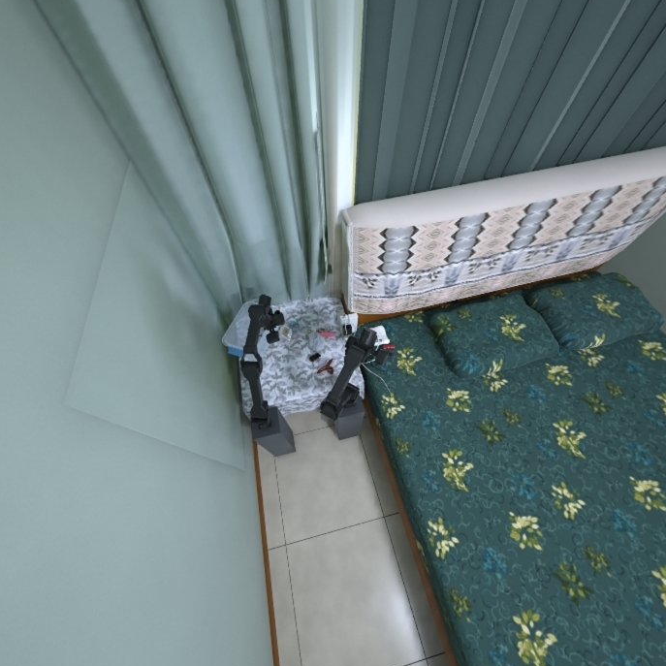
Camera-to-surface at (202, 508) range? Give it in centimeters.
Roughly 91 centimeters from the viewpoint.

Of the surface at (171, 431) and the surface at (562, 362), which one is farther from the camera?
I'd go with the surface at (562, 362).

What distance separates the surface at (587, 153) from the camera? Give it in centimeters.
148 centimeters or so.

